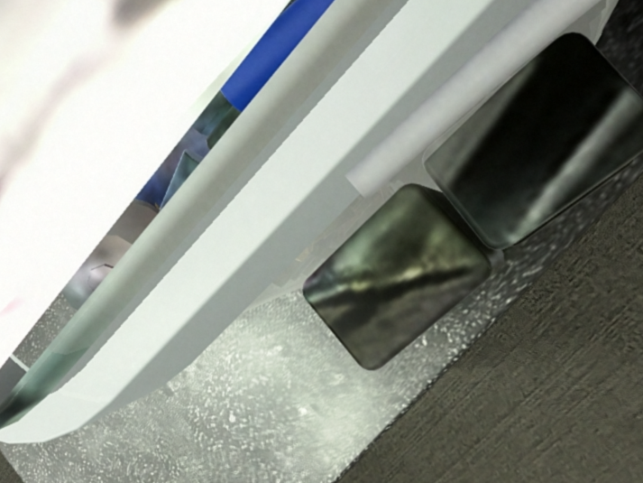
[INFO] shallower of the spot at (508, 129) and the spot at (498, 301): The spot at (508, 129).
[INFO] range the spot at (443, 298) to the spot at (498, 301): 120 mm.
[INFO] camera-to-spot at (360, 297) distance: 197 mm.
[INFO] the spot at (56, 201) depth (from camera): 61 mm.
